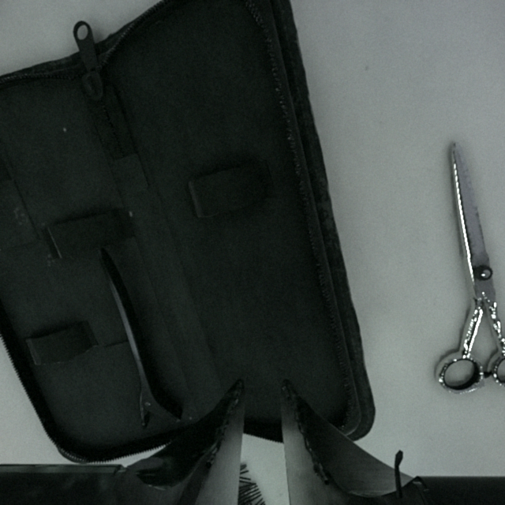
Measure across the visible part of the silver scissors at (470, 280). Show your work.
Real span ≈ 12.9 cm
Edges: (470, 179), (470, 391)
Apparent span = 391 - 179 = 212 px
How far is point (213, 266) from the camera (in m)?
0.166
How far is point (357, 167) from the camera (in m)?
0.174
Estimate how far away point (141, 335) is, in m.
0.181
